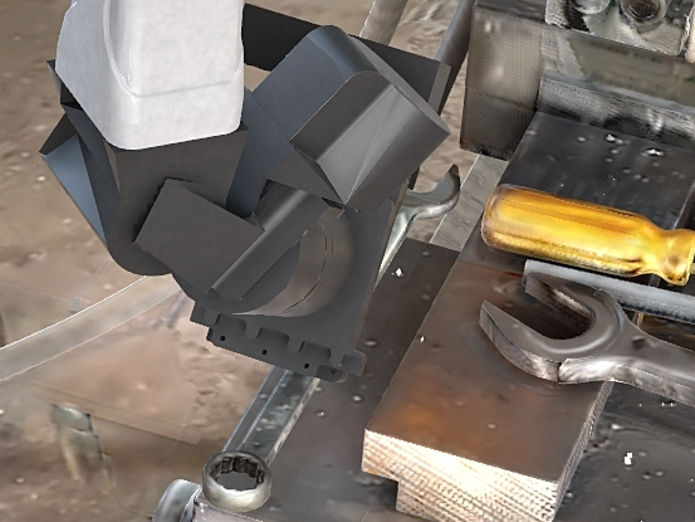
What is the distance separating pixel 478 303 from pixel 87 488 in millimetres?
1184

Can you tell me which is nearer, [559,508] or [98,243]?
[559,508]

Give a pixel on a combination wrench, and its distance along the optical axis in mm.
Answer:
[253, 447], 1363 mm

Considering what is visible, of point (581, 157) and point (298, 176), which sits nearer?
point (298, 176)

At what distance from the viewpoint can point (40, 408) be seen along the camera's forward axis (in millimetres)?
2645

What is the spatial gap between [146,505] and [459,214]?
0.368 m

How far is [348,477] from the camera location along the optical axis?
54.91 inches

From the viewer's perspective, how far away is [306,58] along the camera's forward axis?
1207 mm

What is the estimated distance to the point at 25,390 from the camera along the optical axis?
2.662 m

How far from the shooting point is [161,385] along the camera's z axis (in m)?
2.681

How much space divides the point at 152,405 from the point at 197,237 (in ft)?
4.919

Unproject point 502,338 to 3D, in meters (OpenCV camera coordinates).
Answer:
(0.072, 0.036, 1.396)

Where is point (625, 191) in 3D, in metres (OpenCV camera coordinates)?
(0.140, -0.035, 1.510)

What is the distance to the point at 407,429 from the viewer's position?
1.358 m

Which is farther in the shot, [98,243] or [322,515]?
[98,243]

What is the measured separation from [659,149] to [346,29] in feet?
5.324

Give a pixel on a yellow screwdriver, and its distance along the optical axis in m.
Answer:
(639, 243), 1.437 m

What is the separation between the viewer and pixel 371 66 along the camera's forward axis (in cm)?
119.7

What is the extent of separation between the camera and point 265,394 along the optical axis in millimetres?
1437
